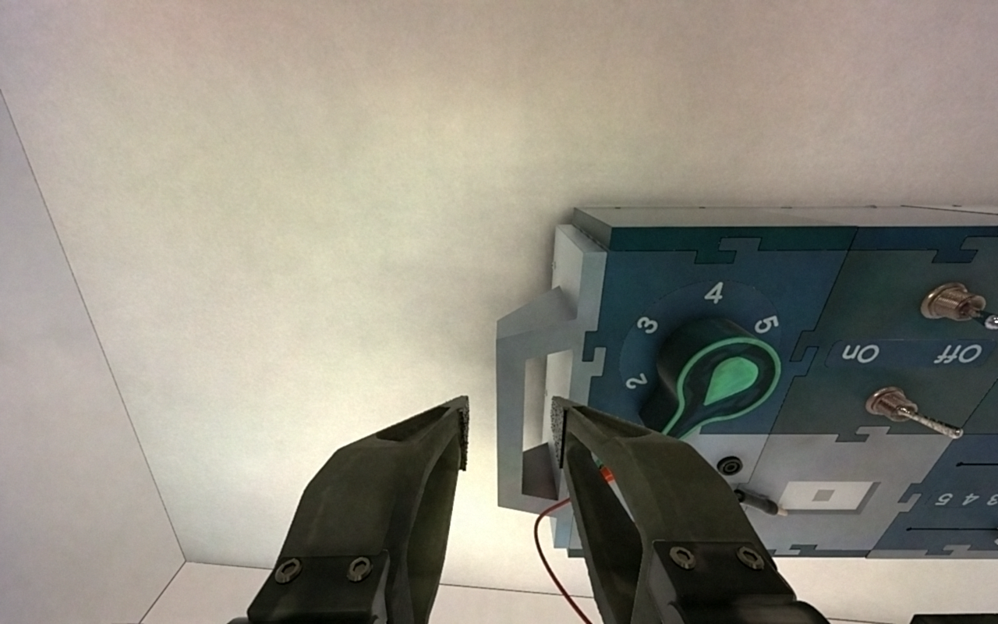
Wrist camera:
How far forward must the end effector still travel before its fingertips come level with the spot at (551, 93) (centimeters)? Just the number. 8.4
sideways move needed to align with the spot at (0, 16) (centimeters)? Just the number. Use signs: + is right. -26.5
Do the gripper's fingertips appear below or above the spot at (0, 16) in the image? below
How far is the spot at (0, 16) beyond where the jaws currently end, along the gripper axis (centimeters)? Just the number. 8.1
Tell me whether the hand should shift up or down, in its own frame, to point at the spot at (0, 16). up
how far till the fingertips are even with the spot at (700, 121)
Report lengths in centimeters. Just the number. 8.5
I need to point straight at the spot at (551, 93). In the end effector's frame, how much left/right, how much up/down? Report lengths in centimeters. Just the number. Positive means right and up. (2.4, 14.4)
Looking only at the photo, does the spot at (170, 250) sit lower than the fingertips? no
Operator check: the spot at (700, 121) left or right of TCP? right
